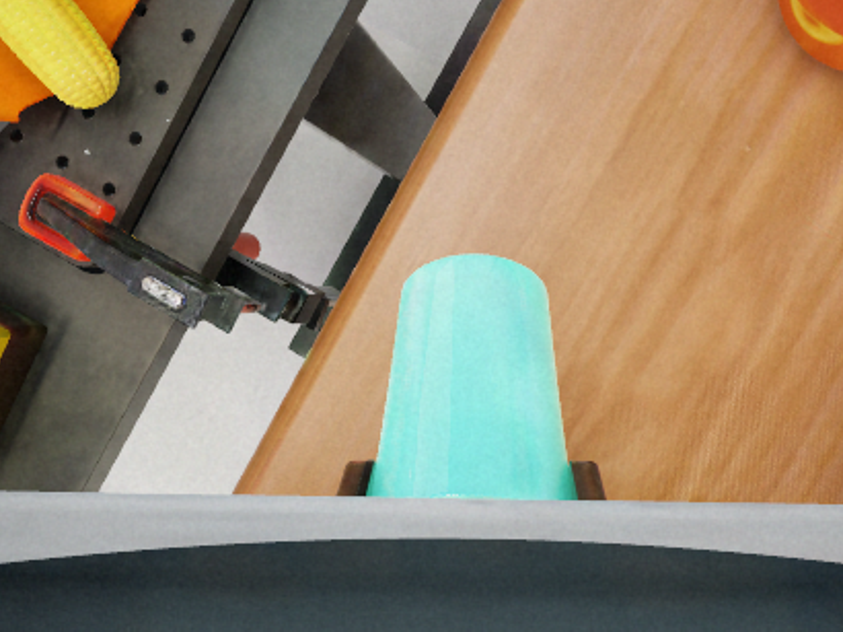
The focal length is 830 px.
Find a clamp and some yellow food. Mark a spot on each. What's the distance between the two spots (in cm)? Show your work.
Clamp: pixel (77, 215), depth ≈ 35.8 cm
Yellow food: pixel (89, 66), depth ≈ 34.0 cm
Gap in the image plane ≈ 6.1 cm
Depth gap = 35.8 − 34.0 = 1.8 cm
Straight-line distance = √(gap in the image plane² + depth gap²) = √(6.1² + 1.8²) = 6.4 cm
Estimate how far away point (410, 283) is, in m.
0.215
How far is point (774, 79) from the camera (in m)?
0.303
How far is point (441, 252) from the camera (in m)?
0.316
